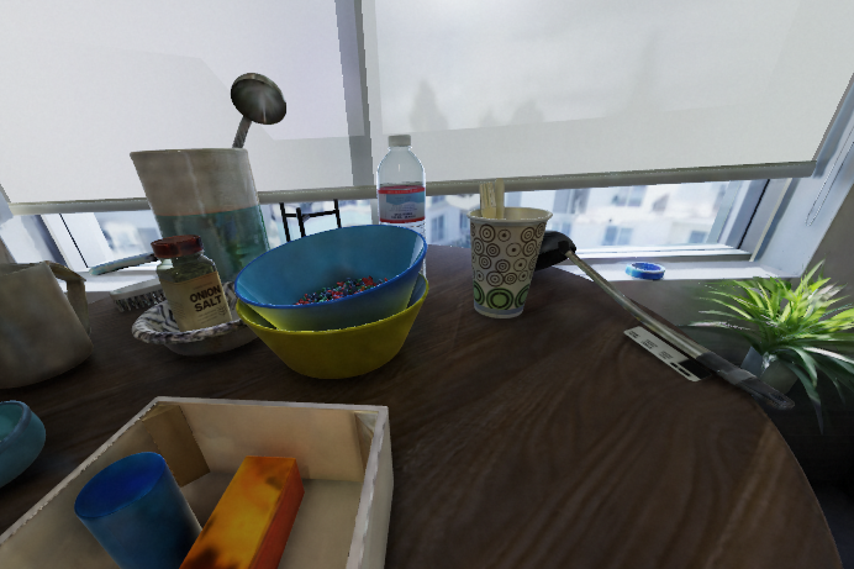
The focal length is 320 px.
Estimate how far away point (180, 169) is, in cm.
35.6
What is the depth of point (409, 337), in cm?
34.3
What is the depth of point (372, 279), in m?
0.36
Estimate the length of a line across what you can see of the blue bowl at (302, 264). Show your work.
True span: about 15.4 cm
Opposite edges: (236, 295), (422, 264)
Span in the image = sqrt((422 - 236)^2 + (295 - 264)^2) = 189 px
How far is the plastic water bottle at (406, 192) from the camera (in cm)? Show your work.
True span: about 6.1 cm
Opposite edges: (377, 192), (425, 192)
Span in the image = 425 - 377 = 48 px
Distance from the camera = focal length * true span / span in the image = 320 * 6.1 / 48 = 40.7 cm
